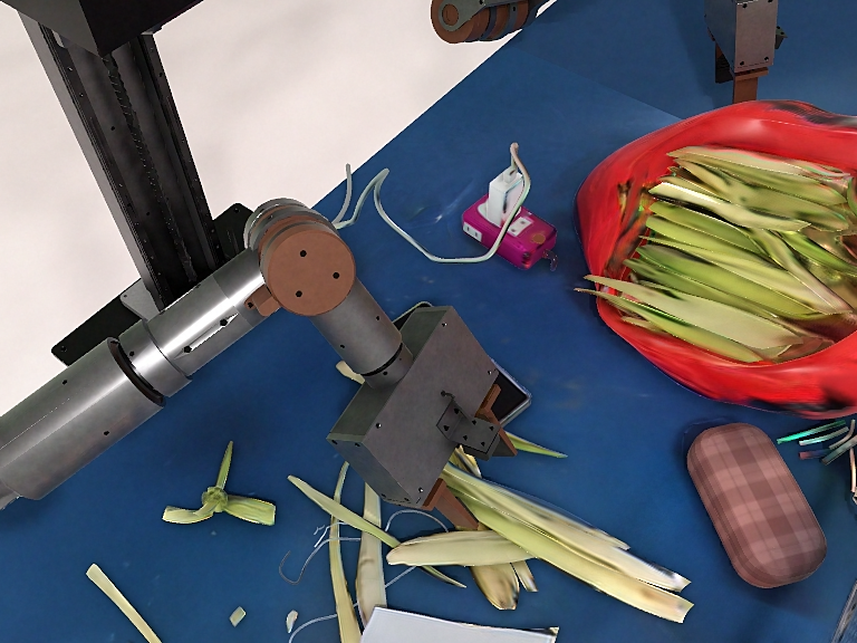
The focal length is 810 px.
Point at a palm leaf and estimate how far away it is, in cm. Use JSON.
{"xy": [498, 581], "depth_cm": 71.4}
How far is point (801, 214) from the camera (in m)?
0.868
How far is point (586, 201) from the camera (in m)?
0.939
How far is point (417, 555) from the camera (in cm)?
71.1
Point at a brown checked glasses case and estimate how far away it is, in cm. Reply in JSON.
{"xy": [740, 492], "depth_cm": 71.0}
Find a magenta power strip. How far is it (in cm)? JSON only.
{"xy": [525, 239], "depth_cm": 92.0}
